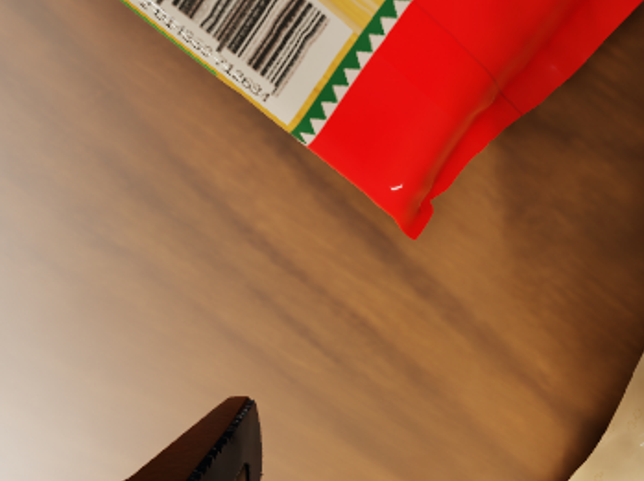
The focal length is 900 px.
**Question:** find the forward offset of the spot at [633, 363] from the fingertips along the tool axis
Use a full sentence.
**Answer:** The remaining forward travel before the fingers are even with the spot at [633, 363] is 11.5 centimetres.

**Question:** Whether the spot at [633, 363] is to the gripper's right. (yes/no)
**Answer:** yes

